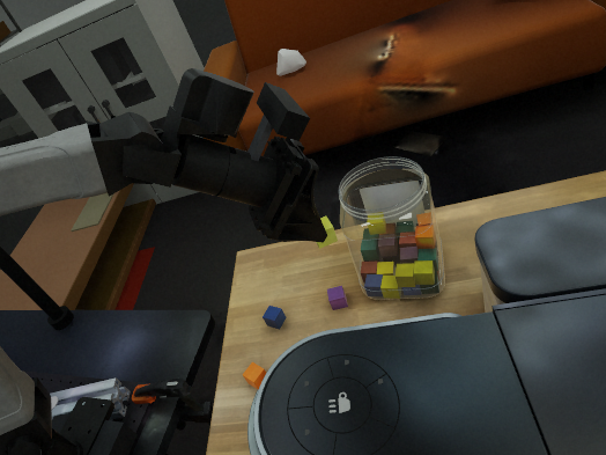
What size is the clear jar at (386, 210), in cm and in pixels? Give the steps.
Actual size ≈ 21.6 cm
Endpoints: (376, 158), (403, 298)
Apparent size = √((403 - 376)² + (298 - 158)²) = 143 px
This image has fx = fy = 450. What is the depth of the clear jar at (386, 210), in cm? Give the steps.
Distance from the camera = focal length · actual size / apparent size = 450 · 21.6 / 143 = 68.0 cm
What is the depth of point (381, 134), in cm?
236.4
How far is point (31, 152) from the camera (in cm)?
40.9
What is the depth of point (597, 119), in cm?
184.7
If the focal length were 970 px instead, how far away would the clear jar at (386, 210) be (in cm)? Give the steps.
Distance from the camera = focal length · actual size / apparent size = 970 · 21.6 / 143 = 146.5 cm
